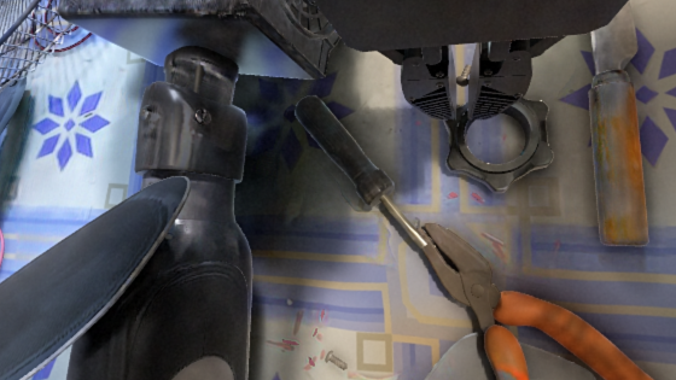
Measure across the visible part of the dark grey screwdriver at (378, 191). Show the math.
True size: about 13.2 cm
Edge pixels: (301, 99), (423, 245)
Apparent size = sqrt((423 - 301)^2 + (245 - 99)^2) = 190 px
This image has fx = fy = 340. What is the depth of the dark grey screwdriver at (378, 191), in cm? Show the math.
Depth = focal length * true size / apparent size = 340 * 13.2 / 190 = 23.6 cm
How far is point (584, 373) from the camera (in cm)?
18.7
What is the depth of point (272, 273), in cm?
25.2
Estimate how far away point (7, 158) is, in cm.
34.0
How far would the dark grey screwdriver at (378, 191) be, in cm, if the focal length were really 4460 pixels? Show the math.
Depth = focal length * true size / apparent size = 4460 * 13.2 / 190 = 309.9 cm
